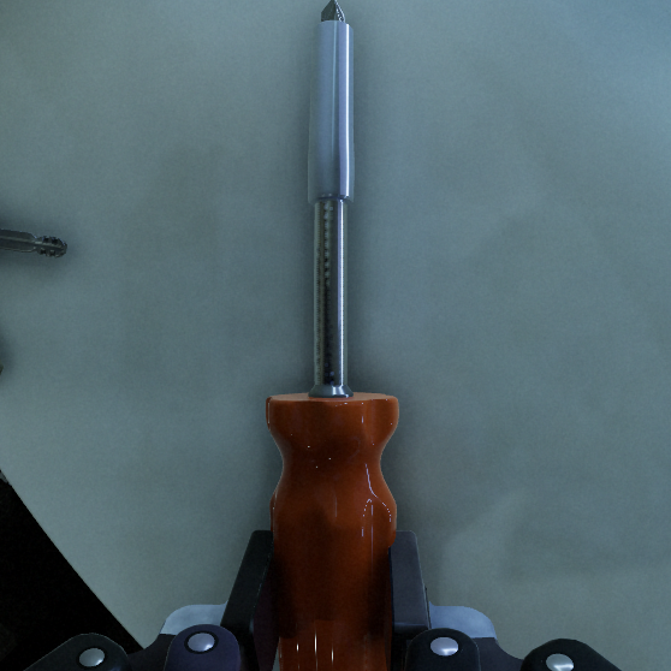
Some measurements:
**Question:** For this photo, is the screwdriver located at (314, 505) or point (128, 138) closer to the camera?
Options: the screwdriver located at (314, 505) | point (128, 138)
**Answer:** the screwdriver located at (314, 505)

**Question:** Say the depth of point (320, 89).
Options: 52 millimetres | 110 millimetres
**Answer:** 110 millimetres

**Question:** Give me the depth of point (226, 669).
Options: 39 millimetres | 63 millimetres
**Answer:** 63 millimetres

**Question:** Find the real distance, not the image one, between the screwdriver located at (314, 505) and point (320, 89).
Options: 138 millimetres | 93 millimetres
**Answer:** 93 millimetres

